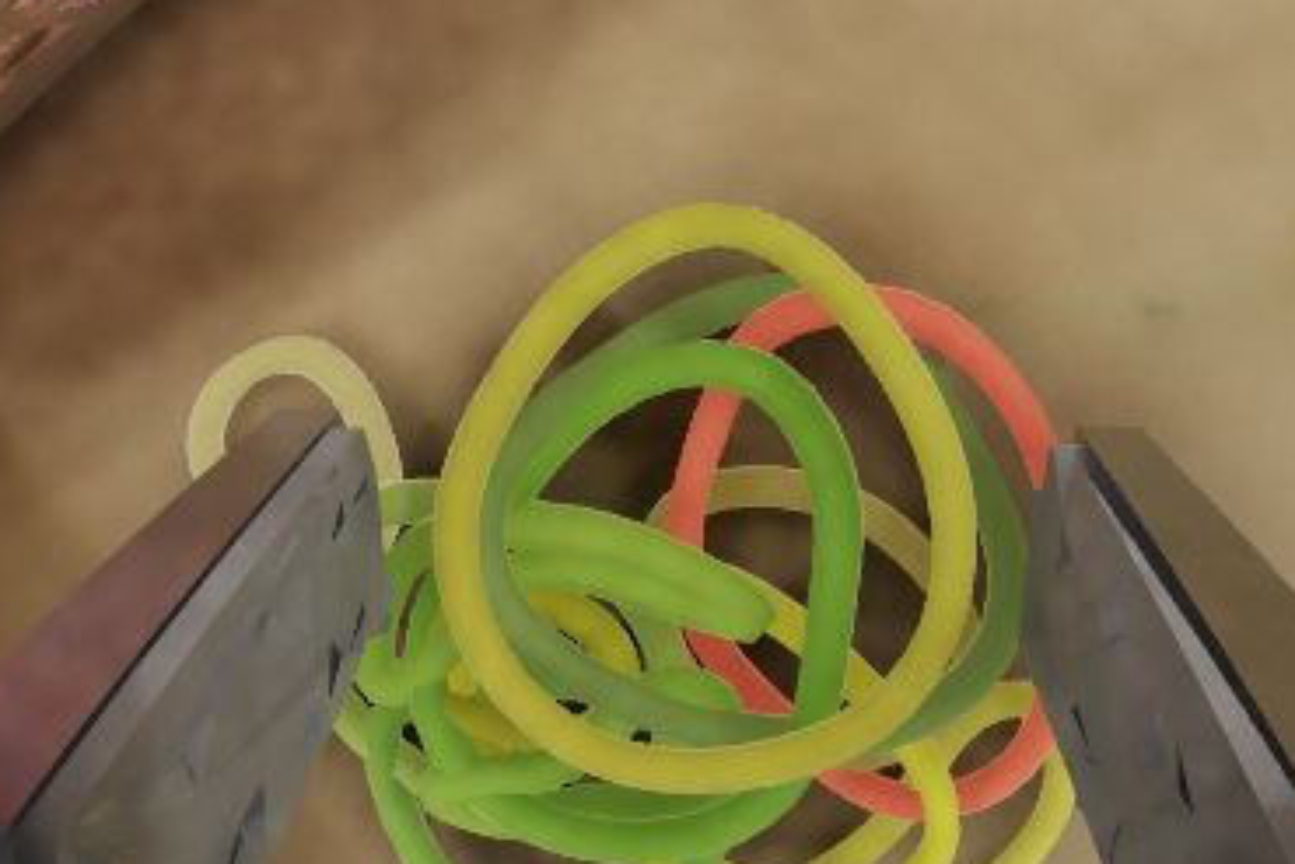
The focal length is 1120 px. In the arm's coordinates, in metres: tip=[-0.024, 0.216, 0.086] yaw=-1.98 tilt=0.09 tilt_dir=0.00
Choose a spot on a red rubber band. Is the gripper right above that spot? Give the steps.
Red rubber band: at (981, 358)
Spot straight below the gripper: (713, 485)
Gap right in the picture ≈ 0.018 m
Gap up in the picture ≈ 0.011 m
Picture right, in the arm's axes = (cos(yaw), sin(yaw)) = (cos(-1.98), sin(-1.98)) = (-0.398, -0.917)
Picture up, in the arm's axes = (-sin(yaw), cos(yaw)) = (0.917, -0.398)
Move = gap right · picture right + gap up · picture up = 0.018 · (-0.398, -0.917) + 0.011 · (0.917, -0.398) = (0.003, -0.021) m
Target = tip + move = (-0.024, 0.216) + (0.003, -0.021) = (-0.021, 0.195) m
Length of the move = √(0.003² + (-0.021)²) = 0.021 m
Lined up (within 0.02 m)? 0.021 ≥ 0.02, so no
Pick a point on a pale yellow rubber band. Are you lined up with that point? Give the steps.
Pale yellow rubber band: at (292, 358)
Spot straight below the gripper: (713, 485)
Gap right in the picture ≈ -0.030 m
Gap up in the picture ≈ 0.009 m
Picture right, in the arm's axes = (cos(yaw), sin(yaw)) = (cos(-1.98), sin(-1.98)) = (-0.398, -0.917)
Picture up, in the arm's axes = (-sin(yaw), cos(yaw)) = (0.917, -0.398)
Move = gap right · picture right + gap up · picture up = -0.030 · (-0.398, -0.917) + 0.009 · (0.917, -0.398) = (0.020, 0.024) m
Target = tip + move = (-0.024, 0.216) + (0.020, 0.024) = (-0.004, 0.240) m
Length of the move = √(0.020² + 0.024²) = 0.031 m
Lined up (within 0.02 m)? 0.031 ≥ 0.02, so no
